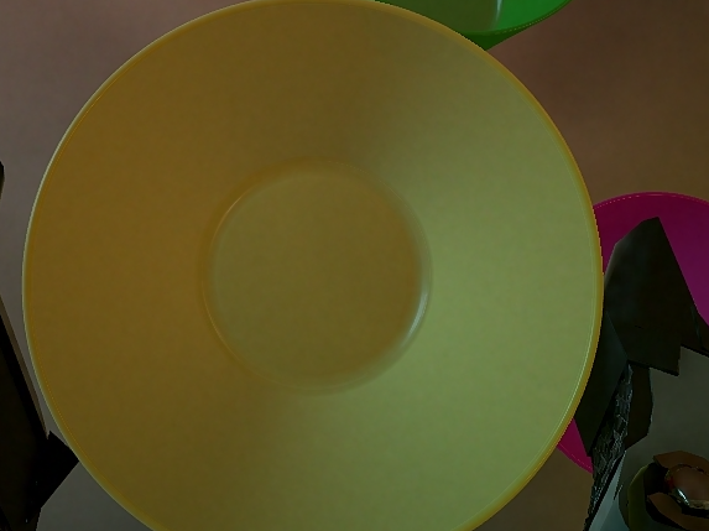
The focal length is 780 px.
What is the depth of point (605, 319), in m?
0.105
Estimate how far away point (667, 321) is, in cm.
10.4
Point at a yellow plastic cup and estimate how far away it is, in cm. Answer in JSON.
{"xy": [291, 374], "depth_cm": 18.7}
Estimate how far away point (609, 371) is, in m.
0.104
